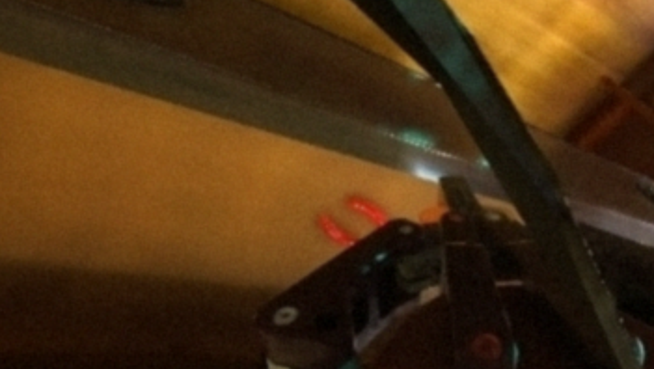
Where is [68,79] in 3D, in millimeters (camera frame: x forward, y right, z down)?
(248, -146, -65)

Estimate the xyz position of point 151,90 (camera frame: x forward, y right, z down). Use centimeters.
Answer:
(15.7, -6.4, -3.8)

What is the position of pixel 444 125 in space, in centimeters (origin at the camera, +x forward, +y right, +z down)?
(21.8, 7.6, -3.8)

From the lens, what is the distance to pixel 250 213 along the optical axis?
34.2cm

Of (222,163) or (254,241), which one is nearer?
(222,163)

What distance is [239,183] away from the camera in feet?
1.039

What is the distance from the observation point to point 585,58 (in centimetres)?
99.5

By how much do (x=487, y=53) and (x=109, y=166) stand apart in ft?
3.234

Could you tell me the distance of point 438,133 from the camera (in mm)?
207

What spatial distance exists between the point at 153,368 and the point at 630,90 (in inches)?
54.93

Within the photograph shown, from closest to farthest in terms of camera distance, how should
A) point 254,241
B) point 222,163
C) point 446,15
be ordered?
point 446,15 → point 222,163 → point 254,241

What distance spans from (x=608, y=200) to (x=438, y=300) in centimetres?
25.2

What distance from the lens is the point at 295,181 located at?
31.9 cm

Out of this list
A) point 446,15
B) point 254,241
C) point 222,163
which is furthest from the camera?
point 254,241

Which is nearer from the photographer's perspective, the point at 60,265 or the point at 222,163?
the point at 222,163

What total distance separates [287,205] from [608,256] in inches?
10.46

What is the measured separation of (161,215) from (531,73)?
1.097 metres

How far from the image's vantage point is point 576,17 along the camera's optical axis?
90.3cm

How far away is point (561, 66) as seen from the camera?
101.1 centimetres

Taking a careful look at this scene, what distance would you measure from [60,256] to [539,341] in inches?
15.08

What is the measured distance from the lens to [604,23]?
0.915m

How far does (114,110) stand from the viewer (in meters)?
0.265
